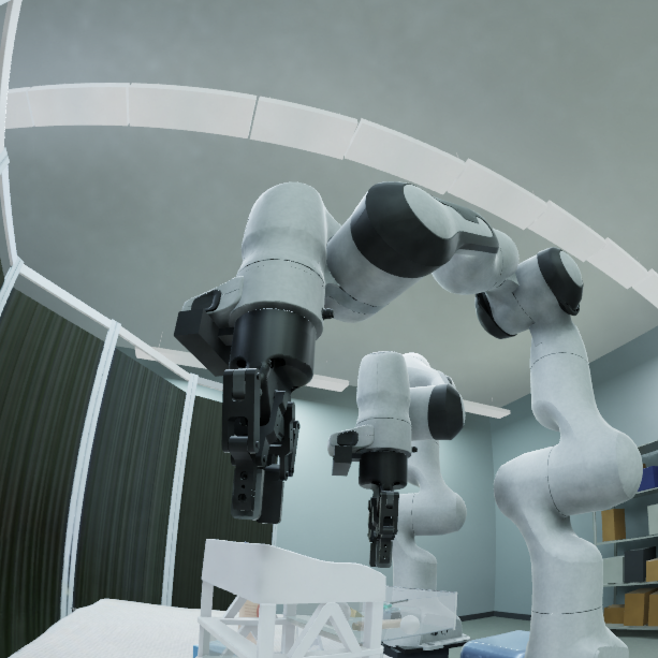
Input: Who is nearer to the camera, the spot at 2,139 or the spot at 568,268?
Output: The spot at 568,268
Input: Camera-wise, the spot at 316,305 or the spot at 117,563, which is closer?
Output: The spot at 316,305
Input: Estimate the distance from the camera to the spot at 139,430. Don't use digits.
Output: One thousand five hundred sixty-four millimetres
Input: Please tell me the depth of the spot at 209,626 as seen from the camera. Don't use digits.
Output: Three hundred sixty-four millimetres
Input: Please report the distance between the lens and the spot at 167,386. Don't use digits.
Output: One thousand eight hundred sixteen millimetres
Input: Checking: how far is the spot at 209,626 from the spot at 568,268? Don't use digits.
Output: Seven hundred thirty-three millimetres
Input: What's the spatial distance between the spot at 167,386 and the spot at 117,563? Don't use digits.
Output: Eight hundred seventy millimetres
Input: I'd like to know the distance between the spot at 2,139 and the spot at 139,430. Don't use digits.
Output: One thousand two hundred ninety-three millimetres
